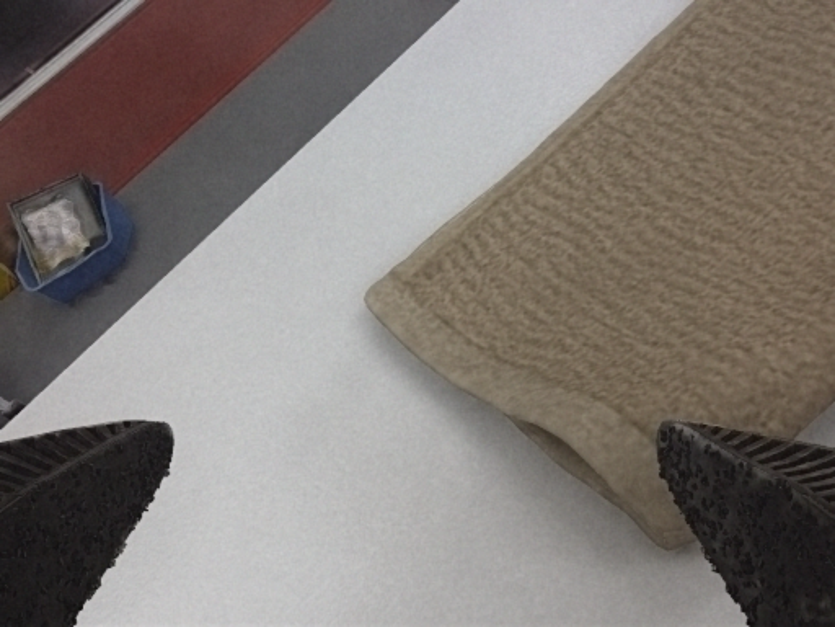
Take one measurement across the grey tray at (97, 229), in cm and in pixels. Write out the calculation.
Real span ≈ 19.6 cm
Edge pixels: (23, 244), (102, 209)
Span in pixels = √((102 - 23)² + (244 - 209)²) = 86 px
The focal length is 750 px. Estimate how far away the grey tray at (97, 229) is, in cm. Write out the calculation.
Distance = focal length · real span / span in pixels = 750 · 19.6 / 86 = 170.9 cm
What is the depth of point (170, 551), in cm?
28.8
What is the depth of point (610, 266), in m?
0.28
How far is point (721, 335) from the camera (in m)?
0.24
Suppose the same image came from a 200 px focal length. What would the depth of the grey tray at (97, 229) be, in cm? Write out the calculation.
Distance = focal length · real span / span in pixels = 200 · 19.6 / 86 = 45.6 cm
